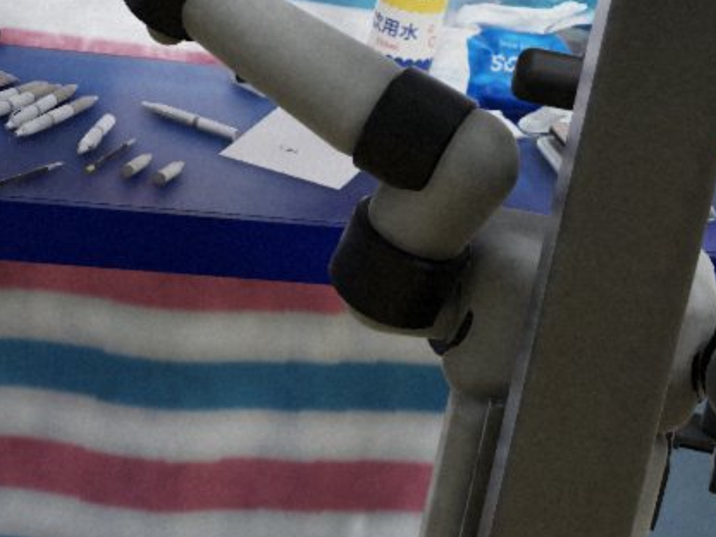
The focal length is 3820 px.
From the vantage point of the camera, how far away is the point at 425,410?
392.8cm

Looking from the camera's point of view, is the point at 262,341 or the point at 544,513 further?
the point at 262,341

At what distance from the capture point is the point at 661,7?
264.9cm

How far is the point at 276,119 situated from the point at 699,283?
0.74m

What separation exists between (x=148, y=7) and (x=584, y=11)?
959mm

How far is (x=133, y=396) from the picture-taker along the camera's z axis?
3.82 metres

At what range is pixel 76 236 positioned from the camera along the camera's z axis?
10.668ft

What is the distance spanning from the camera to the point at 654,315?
273.2 centimetres

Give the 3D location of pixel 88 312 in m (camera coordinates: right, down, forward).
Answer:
(-0.266, 0.043, 3.777)

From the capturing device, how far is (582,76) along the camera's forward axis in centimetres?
275.0

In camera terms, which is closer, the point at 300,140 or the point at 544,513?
the point at 544,513

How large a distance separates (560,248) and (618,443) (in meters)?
0.16

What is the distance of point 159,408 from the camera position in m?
3.83

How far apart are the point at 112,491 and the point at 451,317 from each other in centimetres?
102.2

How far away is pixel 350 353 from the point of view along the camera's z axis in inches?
152.54

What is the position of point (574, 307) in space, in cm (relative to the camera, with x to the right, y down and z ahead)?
(15.4, 2.8, 273.1)

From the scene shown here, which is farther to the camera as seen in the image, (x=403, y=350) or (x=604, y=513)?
(x=403, y=350)
